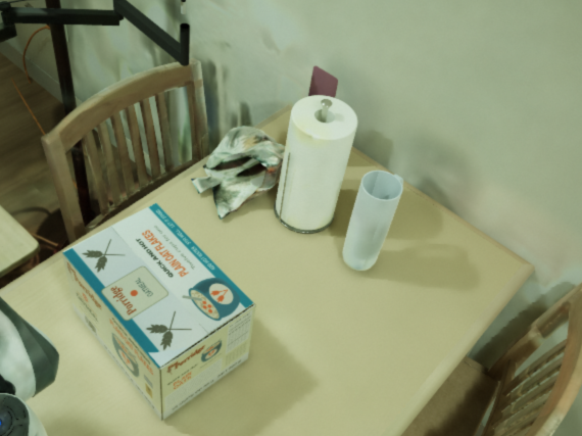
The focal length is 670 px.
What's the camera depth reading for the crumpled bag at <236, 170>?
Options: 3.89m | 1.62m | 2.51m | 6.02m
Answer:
1.62m
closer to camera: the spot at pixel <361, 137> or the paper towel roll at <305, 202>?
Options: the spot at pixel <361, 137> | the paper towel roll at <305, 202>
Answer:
the paper towel roll at <305, 202>
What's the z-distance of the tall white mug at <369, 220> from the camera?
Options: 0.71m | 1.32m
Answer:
1.32m
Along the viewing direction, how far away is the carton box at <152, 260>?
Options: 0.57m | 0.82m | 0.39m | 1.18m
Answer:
1.18m
